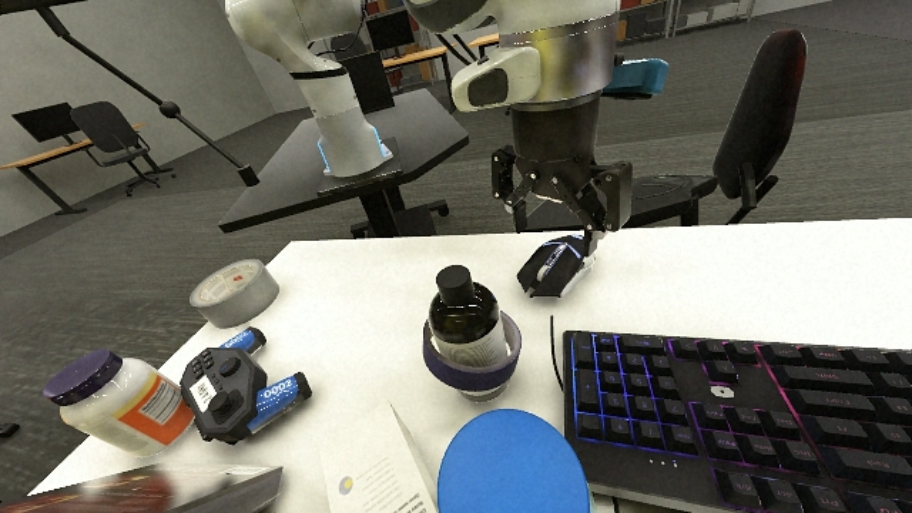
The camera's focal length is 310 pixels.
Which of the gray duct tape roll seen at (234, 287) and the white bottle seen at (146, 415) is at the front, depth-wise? The white bottle
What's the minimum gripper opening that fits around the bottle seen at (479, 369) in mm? 95 mm
